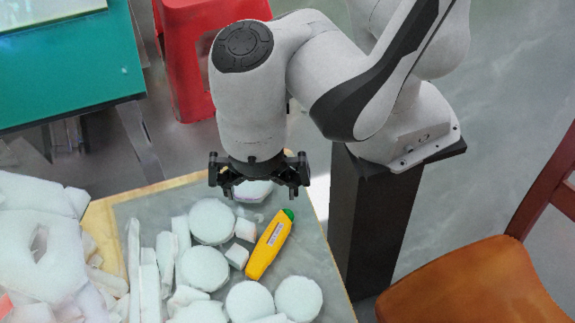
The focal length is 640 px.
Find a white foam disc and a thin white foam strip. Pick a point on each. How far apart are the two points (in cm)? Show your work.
White foam disc: pixel (208, 230), depth: about 113.6 cm
Thin white foam strip: pixel (133, 260), depth: about 109.4 cm
Gap across the image: about 13.2 cm
Depth gap = 113.6 - 109.4 = 4.2 cm
Distance = sqrt(gap across the image^2 + depth gap^2) = sqrt(13.2^2 + 4.2^2) = 13.9 cm
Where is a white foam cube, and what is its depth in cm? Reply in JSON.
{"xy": [236, 253], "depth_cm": 110.9}
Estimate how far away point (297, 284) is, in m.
1.077
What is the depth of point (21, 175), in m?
1.051
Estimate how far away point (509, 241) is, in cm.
147.5
